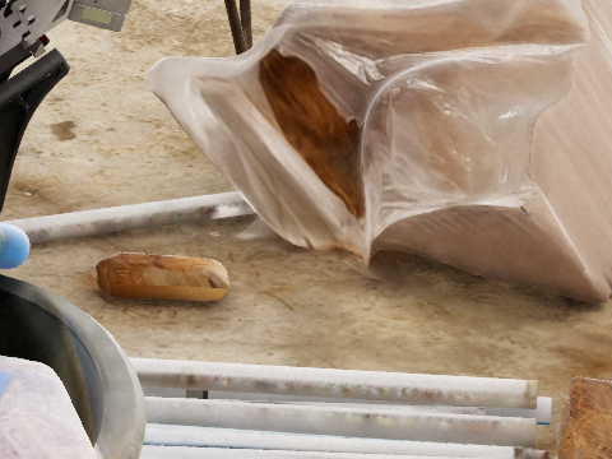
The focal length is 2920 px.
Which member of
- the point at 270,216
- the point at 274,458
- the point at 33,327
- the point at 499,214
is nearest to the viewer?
the point at 33,327

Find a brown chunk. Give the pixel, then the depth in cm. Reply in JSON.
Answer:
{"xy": [130, 269], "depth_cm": 184.8}

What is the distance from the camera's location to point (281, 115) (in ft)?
6.37

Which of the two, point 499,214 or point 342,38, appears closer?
point 499,214

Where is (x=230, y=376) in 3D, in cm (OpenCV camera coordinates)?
(-4.3, 8.4, 167.2)

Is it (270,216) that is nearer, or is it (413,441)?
(413,441)

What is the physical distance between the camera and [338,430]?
1653 mm

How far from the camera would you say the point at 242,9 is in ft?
7.22

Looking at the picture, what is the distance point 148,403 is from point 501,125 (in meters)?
0.33

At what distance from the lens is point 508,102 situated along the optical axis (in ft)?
6.13

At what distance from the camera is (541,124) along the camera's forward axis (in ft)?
6.03

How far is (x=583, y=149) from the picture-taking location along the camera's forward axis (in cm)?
187.7

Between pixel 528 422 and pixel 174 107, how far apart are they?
39.0 centimetres

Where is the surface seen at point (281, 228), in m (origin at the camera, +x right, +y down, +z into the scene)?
(-0.016, 0.000, 1.928)

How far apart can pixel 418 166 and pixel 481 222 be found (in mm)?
69

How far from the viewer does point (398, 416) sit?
5.422 ft

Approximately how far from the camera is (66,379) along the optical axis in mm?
1400

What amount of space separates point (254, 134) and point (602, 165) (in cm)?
23.1

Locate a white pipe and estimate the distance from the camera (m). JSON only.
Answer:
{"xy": [121, 218], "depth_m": 1.945}
